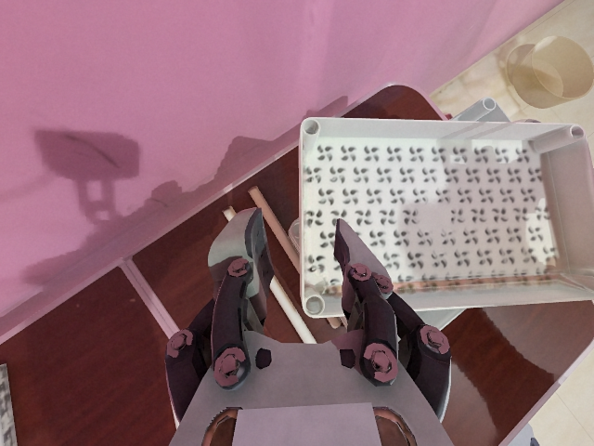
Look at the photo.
Relative to the camera, is pixel (x=508, y=181) farther off than pixel (x=219, y=367)? Yes.
In terms of distance from the camera, does pixel (x=400, y=263) exceed pixel (x=258, y=308)? Yes.
Find the depth of pixel (x=339, y=144). In m, please. 0.208 meters.
What's the depth of pixel (x=309, y=283) in this frame (m)? 0.189 meters.
how far away is pixel (x=538, y=281) from the camera in this shot
In m, please. 0.208 meters.
